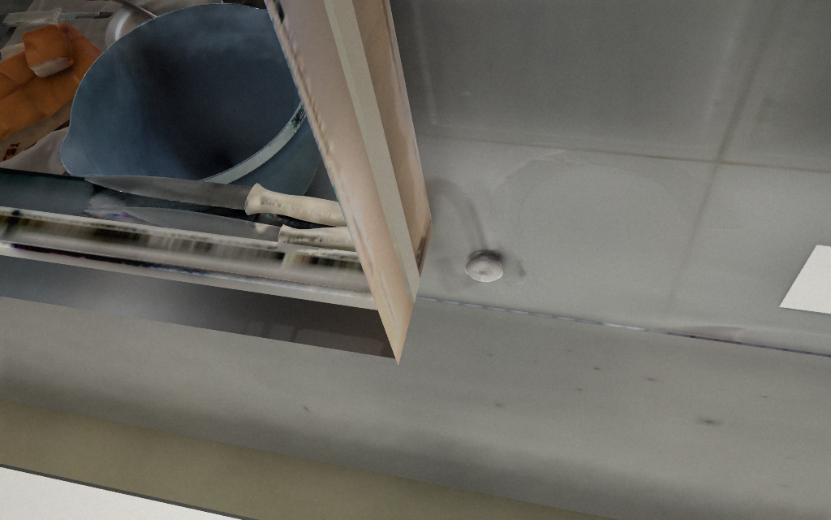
**Question:** I'm wondering whether the bread roll at <46, 58> is less wide than 20 centimeters.
**Answer:** Yes.

**Question:** how far apart the kitchen knife at <306, 210> and the bread roll at <46, 58>
Measure in cm. Round it.
**Answer:** Approximately 66 centimeters.

**Question:** Guess how far the kitchen knife at <306, 210> is from the lens. Measure in cm. Round it.
**Answer:** Maybe 79 centimeters.

